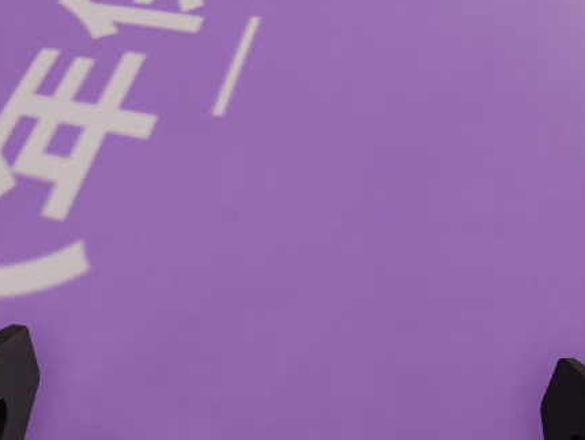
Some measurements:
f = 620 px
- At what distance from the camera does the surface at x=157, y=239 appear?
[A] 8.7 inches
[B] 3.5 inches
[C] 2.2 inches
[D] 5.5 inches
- D
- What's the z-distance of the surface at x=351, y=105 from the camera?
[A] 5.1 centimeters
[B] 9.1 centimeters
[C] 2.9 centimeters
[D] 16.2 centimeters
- D
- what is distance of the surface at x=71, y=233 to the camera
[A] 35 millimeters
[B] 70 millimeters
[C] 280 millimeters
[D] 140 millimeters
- D
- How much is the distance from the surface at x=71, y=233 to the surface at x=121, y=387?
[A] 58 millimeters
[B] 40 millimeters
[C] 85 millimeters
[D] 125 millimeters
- B
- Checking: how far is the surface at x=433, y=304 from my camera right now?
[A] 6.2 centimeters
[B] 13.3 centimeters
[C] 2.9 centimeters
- B
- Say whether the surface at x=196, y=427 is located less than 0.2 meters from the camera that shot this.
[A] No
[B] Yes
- B
